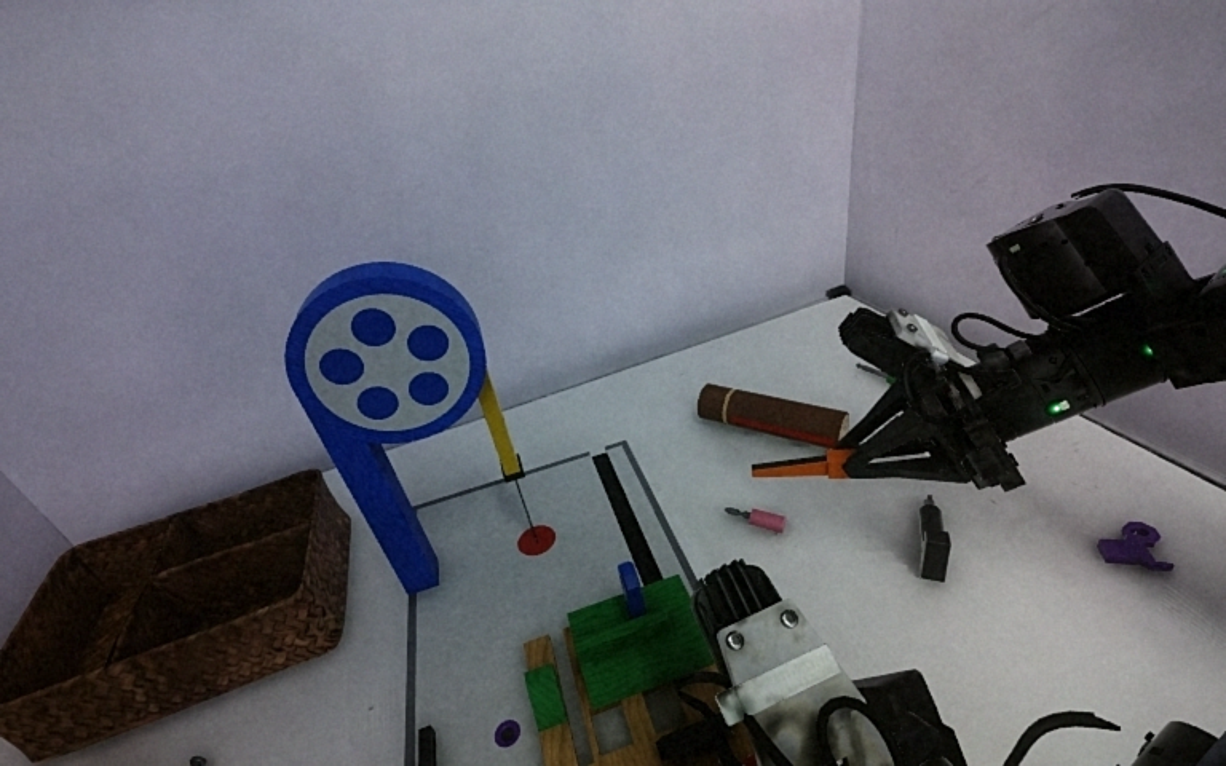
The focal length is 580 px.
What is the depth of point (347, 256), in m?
0.685
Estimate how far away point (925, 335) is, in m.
0.377
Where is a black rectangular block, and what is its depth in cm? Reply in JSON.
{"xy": [936, 535], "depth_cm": 48.6}
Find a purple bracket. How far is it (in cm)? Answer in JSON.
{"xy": [1123, 554], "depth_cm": 48.0}
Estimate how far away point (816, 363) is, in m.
0.799
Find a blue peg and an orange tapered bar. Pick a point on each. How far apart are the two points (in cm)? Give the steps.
Blue peg: pixel (632, 581), depth ≈ 36.9 cm
Orange tapered bar: pixel (822, 463), depth ≈ 45.2 cm
Offset across the image ≈ 16.2 cm
Depth offset = 45.2 − 36.9 = 8.3 cm
Straight-line distance = √(offset across the image² + depth offset²) = √(16.2² + 8.3²) = 18.2 cm
